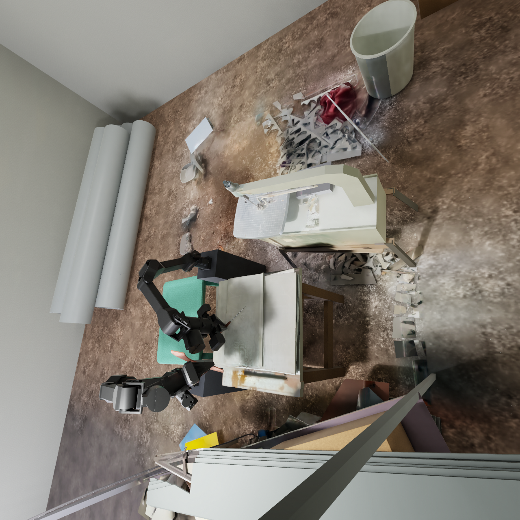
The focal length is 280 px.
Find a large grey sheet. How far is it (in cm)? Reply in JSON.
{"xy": [281, 313], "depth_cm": 104.2}
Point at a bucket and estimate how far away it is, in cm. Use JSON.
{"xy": [393, 44], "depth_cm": 145.7}
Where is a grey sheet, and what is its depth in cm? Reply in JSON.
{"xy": [250, 340], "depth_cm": 109.9}
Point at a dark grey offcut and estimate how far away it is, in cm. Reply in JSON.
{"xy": [401, 347], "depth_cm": 119.5}
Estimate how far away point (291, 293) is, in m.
1.031
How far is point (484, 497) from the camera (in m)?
0.446
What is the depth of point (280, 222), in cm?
108.0
